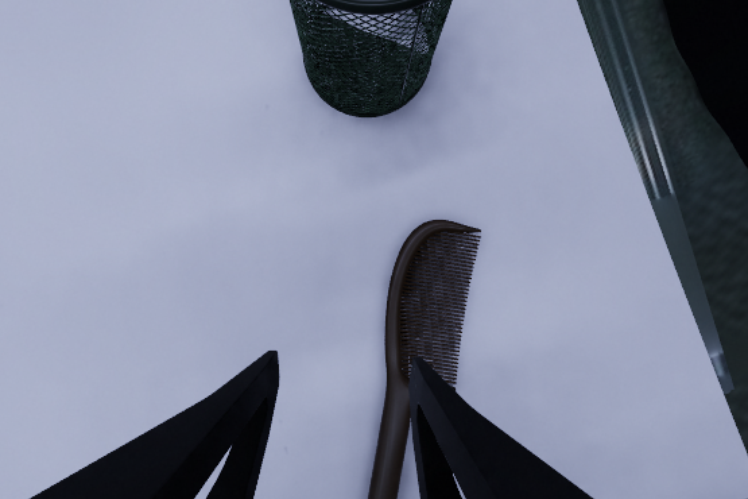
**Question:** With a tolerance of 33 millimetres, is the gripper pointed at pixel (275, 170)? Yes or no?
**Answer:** No.

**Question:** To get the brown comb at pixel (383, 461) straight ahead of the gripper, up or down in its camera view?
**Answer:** Down.

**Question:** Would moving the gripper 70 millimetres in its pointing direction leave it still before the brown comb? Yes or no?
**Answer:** No.

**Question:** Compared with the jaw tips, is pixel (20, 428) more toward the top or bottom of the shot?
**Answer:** Bottom.

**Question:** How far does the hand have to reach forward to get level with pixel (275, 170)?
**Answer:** ~134 millimetres.

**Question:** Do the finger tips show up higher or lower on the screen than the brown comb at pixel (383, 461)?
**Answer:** Higher.

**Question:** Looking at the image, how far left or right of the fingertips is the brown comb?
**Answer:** Right: 20 millimetres.

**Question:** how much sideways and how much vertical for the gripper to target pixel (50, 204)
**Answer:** Left: 203 millimetres and up: 22 millimetres.

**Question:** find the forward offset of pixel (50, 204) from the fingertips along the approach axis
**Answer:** ~125 millimetres.

